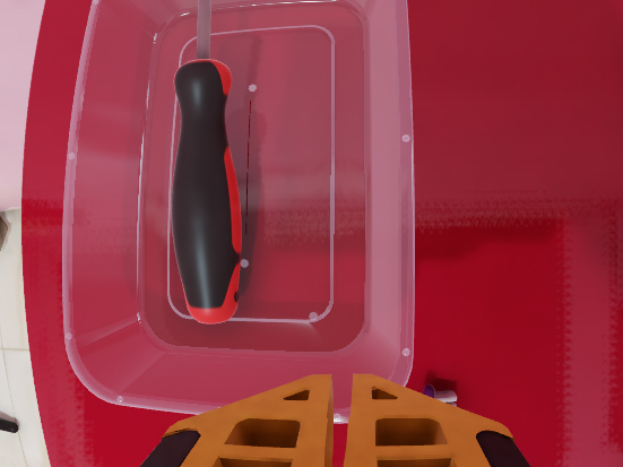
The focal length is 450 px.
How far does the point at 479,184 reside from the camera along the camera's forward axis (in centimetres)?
16.3

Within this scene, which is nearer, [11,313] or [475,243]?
[475,243]

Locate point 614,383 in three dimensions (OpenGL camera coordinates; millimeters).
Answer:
(126, -62, -150)

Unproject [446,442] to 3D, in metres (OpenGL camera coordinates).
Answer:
(0.020, -0.031, -0.059)

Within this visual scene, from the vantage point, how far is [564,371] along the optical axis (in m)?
0.15

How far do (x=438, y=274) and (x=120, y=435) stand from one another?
15.4cm

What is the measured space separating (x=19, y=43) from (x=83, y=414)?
329mm

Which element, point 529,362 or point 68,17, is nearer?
point 529,362

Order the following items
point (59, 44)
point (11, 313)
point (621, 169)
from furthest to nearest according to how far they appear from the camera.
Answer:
point (11, 313) → point (59, 44) → point (621, 169)

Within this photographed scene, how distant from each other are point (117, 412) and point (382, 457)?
16.1 centimetres

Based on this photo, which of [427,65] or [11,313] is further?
[11,313]

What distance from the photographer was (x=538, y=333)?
156 mm

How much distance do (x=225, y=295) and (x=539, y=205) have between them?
12.3 cm

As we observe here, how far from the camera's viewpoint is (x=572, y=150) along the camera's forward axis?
0.520ft

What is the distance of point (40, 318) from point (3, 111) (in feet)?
1.34

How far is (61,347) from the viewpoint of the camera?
0.594 feet

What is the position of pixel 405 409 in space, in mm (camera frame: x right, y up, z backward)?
(16, -30, -70)

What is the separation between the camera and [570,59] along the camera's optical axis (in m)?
0.16

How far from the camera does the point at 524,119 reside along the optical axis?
0.16 meters

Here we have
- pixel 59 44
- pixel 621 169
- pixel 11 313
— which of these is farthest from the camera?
pixel 11 313

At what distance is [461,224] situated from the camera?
0.16 metres

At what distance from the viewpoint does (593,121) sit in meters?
0.16

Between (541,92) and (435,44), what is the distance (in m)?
0.05
